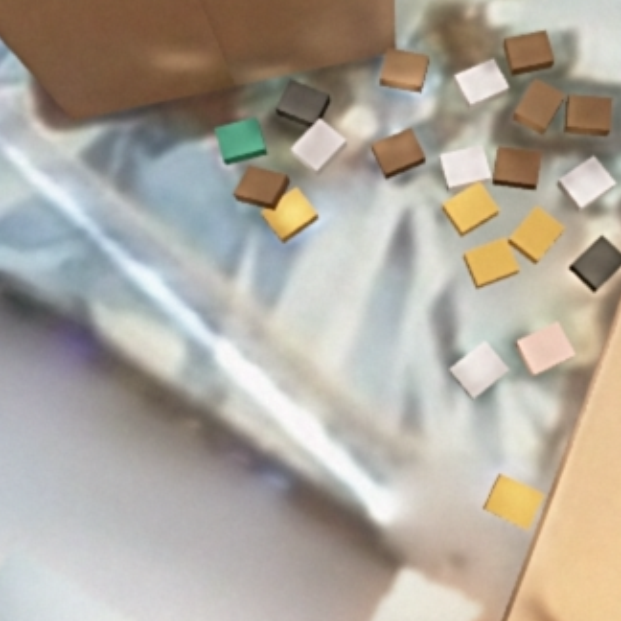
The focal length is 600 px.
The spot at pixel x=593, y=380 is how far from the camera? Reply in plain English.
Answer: That's 12.9 cm.
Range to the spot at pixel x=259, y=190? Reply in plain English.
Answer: I'd estimate 15.3 cm.
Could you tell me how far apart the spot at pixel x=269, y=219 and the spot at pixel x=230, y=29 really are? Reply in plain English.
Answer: I get 4.2 cm.
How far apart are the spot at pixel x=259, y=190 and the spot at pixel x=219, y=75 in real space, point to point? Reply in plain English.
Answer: Around 3.2 cm, point to point.
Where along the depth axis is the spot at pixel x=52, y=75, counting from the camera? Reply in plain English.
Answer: Approximately 15.7 cm.
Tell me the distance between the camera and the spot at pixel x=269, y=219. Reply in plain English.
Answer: It's 15.3 cm away.
